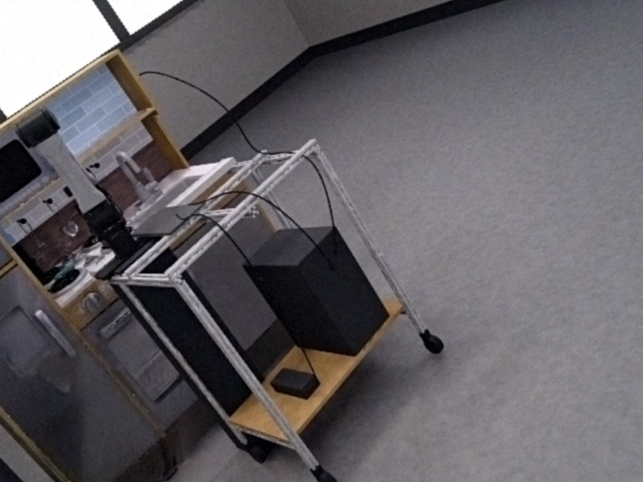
the spot at 306,230 distance to camera:
6.4 feet
deeper of the spot at 640,357 and the grey fridge door at pixel 90,442:
the grey fridge door at pixel 90,442
camera-to-spot at 568,135 distance:
9.0 feet
